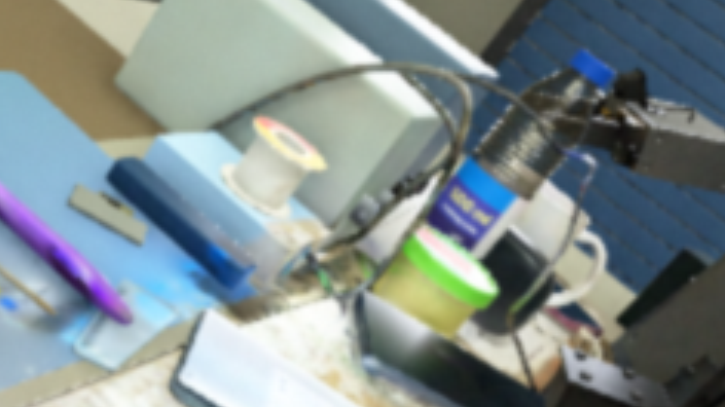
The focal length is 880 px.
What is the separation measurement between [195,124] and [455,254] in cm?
19.2

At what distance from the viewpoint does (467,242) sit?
2.072 feet

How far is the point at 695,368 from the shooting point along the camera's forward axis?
11.41 inches

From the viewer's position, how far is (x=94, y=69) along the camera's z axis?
0.604 metres

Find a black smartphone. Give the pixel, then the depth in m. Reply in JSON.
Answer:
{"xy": [458, 383], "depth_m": 0.517}

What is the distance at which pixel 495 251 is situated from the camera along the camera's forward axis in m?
0.680

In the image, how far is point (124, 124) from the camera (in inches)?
21.87

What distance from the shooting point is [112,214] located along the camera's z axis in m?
0.435

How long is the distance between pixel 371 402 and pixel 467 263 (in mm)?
167

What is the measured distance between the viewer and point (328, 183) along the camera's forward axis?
558mm

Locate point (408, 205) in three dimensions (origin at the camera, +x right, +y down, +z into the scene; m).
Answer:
(0.044, 0.002, 0.879)

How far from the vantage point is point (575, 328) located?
86.5 centimetres

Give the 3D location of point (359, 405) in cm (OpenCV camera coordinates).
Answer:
(-0.2, 10.2, 44.4)
